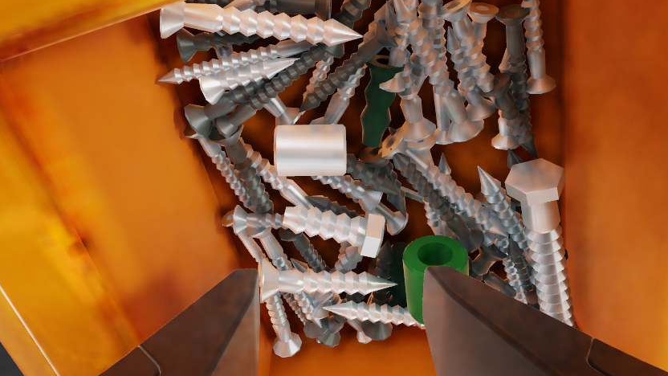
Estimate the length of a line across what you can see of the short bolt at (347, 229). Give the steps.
Actual size: about 2.3 cm
Edge pixels: (284, 217), (382, 236)
Apparent size = sqrt((382 - 284)^2 + (236 - 217)^2) = 100 px
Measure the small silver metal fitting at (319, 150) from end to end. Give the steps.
Actual size: about 1.5 cm
Edge pixels: (273, 150), (345, 150)
Apparent size = 345 - 273 = 72 px
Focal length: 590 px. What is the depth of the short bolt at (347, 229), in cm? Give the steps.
Distance = focal length * actual size / apparent size = 590 * 2.3 / 100 = 13.6 cm
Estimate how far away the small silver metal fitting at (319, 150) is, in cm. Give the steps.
Distance = focal length * actual size / apparent size = 590 * 1.5 / 72 = 12.3 cm
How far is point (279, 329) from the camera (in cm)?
16.2
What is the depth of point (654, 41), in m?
0.093
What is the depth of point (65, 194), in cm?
8.8
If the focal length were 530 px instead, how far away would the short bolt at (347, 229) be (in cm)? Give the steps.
Distance = focal length * actual size / apparent size = 530 * 2.3 / 100 = 12.2 cm
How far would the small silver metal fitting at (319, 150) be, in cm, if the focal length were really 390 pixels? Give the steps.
Distance = focal length * actual size / apparent size = 390 * 1.5 / 72 = 8.1 cm
